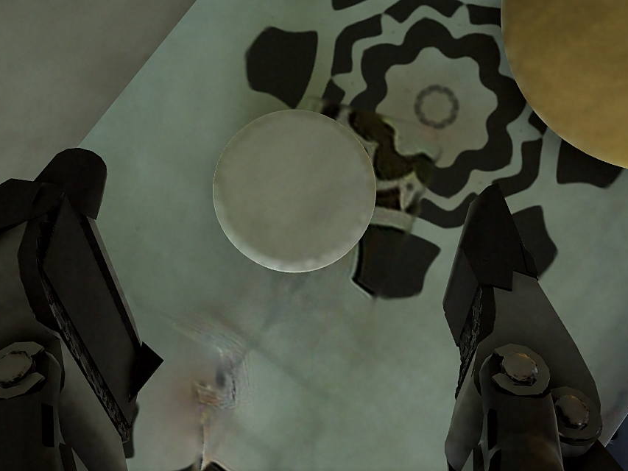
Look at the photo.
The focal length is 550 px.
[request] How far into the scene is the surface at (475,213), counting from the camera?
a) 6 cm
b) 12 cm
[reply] b) 12 cm
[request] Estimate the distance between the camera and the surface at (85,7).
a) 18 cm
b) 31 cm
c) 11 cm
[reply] a) 18 cm
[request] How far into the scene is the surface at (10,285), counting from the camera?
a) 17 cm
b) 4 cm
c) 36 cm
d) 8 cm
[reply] d) 8 cm
